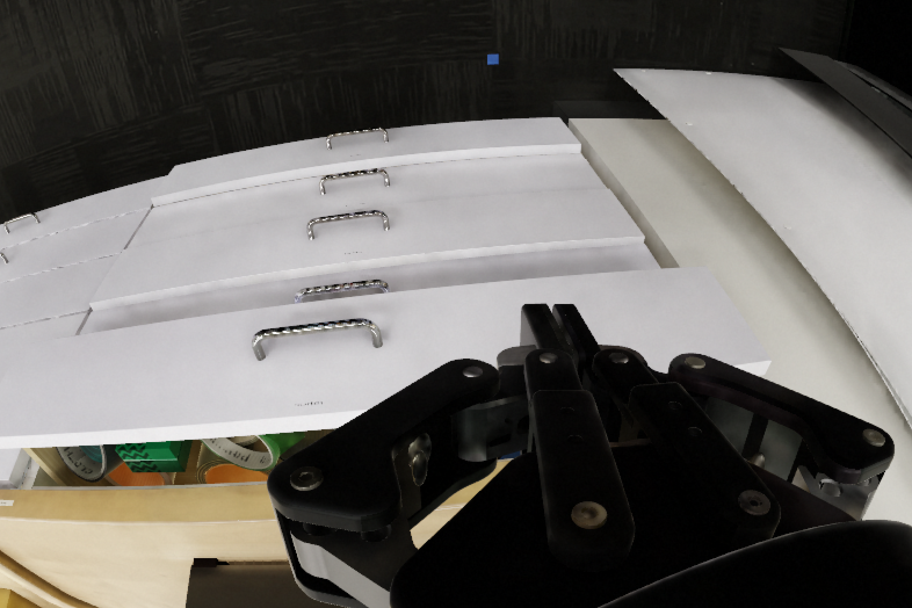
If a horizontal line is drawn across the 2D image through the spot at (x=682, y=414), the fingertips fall above it.
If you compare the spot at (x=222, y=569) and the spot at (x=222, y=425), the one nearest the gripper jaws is the spot at (x=222, y=425).
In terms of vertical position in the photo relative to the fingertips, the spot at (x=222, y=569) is further down.
